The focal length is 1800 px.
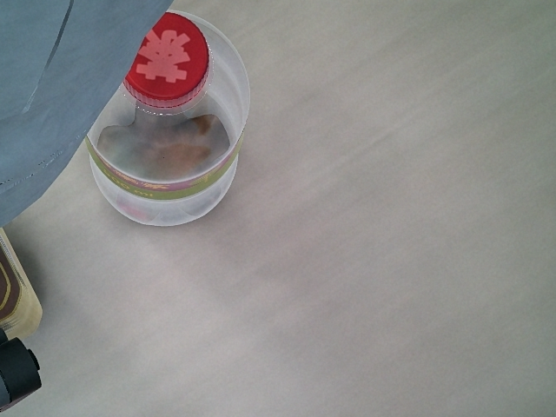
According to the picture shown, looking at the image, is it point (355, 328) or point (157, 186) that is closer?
point (157, 186)

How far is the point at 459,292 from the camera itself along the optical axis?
0.809 m

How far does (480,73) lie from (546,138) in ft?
0.138

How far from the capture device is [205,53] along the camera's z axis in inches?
22.61

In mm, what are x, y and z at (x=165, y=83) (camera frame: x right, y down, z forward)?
(-36, -40, 572)

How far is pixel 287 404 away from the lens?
2.617 feet

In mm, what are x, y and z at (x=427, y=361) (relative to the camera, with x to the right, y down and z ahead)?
(67, 68, 805)

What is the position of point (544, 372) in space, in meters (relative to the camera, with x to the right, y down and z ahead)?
(0.119, 0.073, 0.808)

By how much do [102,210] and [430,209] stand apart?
0.147 meters

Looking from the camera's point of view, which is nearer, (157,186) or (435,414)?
(157,186)

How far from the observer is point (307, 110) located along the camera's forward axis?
814 millimetres

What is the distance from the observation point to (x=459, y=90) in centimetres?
82.0

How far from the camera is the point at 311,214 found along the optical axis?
808mm

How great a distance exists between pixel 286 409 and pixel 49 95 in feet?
1.898

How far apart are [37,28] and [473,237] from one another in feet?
2.053

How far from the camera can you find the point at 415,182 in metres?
0.814

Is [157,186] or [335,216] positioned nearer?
[157,186]

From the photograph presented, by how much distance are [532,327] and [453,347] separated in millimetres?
37

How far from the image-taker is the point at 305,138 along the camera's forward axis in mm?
812

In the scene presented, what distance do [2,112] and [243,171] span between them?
58.2 cm

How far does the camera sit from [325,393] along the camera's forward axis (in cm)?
80.0
